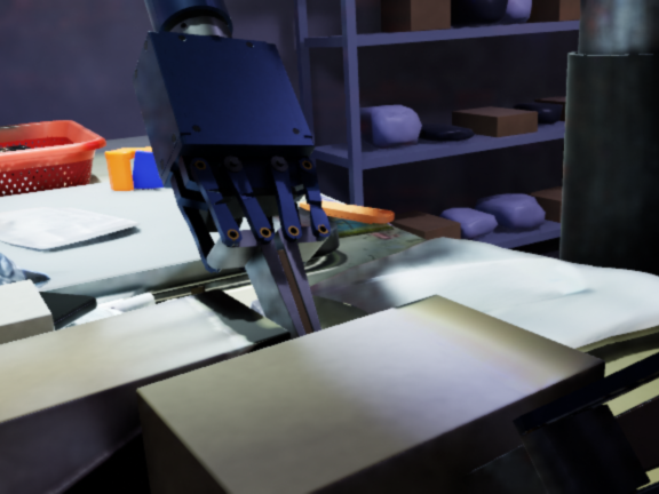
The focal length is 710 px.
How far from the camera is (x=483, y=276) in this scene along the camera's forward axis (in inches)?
27.34

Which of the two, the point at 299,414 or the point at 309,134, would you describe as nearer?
the point at 299,414

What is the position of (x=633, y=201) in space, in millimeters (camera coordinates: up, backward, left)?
(44, -709, -299)

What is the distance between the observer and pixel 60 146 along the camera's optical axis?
1098 mm

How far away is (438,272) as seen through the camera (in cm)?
72.0

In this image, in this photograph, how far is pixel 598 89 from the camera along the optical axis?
703mm

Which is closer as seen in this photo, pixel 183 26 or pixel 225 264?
pixel 225 264

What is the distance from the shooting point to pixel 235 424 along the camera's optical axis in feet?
0.832

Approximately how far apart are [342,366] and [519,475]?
0.308 feet

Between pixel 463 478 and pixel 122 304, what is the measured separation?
481mm

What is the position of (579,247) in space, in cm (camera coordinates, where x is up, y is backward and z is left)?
(-0.1, -76.4, -26.5)

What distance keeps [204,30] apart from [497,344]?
0.821 ft

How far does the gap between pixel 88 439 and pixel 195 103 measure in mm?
186

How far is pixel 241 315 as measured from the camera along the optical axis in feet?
1.155

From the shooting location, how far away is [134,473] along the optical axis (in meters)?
0.300

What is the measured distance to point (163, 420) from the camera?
260 millimetres

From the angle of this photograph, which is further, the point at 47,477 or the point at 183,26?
the point at 183,26
